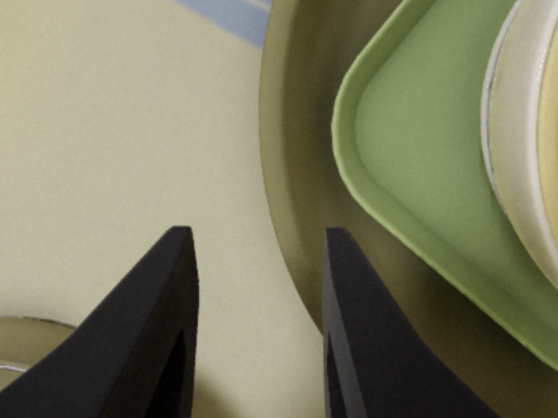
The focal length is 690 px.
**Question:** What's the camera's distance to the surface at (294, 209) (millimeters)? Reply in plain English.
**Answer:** 173 mm or so.

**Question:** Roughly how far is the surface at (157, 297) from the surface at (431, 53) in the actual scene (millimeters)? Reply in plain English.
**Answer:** About 147 mm apart.

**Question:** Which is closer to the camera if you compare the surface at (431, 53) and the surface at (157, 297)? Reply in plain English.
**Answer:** The surface at (157, 297) is nearer.

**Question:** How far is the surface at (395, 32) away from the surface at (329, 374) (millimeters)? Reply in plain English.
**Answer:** Approximately 123 mm.

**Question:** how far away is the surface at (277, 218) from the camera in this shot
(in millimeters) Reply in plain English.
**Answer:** Roughly 170 mm from the viewpoint.

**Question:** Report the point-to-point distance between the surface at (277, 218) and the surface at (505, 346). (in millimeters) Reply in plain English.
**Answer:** About 99 mm apart.

